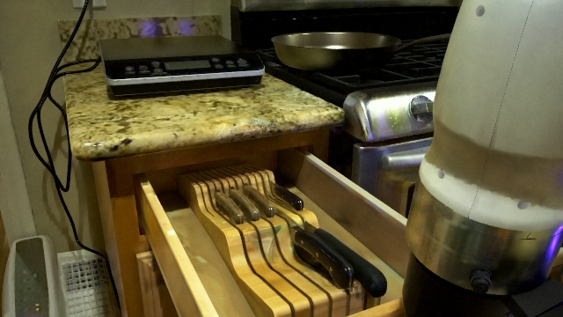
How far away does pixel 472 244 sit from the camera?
9.96 inches

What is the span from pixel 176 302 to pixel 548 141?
462 millimetres

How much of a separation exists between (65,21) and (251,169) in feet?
2.15

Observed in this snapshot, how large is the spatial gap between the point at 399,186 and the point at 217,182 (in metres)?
0.32

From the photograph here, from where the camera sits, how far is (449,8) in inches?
57.30

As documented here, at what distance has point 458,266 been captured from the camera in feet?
0.86

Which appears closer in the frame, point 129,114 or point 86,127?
point 86,127

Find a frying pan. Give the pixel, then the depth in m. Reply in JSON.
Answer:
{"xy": [370, 50], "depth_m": 0.880}

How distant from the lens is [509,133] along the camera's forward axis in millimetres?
219

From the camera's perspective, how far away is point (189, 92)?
875 millimetres

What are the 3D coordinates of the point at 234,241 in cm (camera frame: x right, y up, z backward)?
(-6.1, -10.7, -59.9)

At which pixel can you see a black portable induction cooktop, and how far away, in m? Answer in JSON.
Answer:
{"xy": [171, 56], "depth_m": 0.875}

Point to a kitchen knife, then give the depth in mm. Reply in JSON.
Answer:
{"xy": [297, 235], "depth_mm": 592}

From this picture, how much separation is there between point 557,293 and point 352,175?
1.779 ft

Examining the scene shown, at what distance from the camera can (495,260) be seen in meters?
0.25

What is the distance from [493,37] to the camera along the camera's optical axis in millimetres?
212

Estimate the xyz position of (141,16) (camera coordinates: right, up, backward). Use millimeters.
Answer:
(-364, 368, -1204)

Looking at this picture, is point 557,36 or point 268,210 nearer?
point 557,36

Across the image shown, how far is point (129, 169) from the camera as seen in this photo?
2.262ft

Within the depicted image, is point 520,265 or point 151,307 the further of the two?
point 151,307
